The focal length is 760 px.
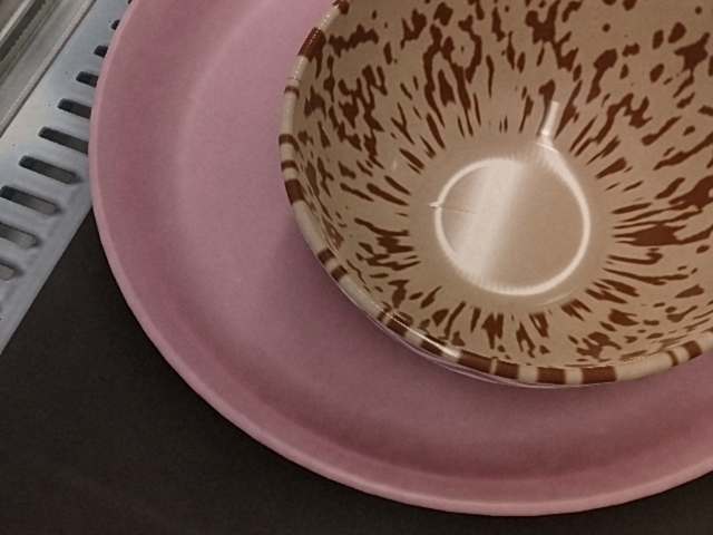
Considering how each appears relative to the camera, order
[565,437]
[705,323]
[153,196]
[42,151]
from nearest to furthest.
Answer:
[705,323], [565,437], [153,196], [42,151]

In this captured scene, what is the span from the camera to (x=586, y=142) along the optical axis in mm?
200

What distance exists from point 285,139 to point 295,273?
0.179 ft

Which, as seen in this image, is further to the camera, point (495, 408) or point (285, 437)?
point (495, 408)

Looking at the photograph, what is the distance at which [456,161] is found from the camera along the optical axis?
0.202m

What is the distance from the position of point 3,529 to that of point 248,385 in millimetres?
69

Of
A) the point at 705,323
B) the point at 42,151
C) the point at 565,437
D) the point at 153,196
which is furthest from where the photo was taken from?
the point at 42,151

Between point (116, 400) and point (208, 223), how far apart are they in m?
0.052

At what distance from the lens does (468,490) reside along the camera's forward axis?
0.517 feet

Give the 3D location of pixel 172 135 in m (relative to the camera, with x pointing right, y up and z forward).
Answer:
(-0.052, 0.037, 0.216)

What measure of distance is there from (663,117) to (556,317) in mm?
57

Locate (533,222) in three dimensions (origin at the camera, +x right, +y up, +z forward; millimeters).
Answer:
(45, 12, 195)

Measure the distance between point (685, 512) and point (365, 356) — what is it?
85mm

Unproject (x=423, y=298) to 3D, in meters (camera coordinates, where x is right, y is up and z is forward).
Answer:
(0.016, -0.007, 0.183)

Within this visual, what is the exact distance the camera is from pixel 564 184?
0.199 meters

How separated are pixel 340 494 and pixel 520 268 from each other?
0.233ft

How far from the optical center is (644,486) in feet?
0.507

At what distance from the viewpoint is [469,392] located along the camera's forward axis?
0.188 m

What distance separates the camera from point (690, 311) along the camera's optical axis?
0.160 meters

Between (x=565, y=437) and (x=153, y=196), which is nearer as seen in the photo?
(x=565, y=437)

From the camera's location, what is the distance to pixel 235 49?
0.230 meters

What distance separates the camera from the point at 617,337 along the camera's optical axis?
0.170 m

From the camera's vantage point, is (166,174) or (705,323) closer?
(705,323)
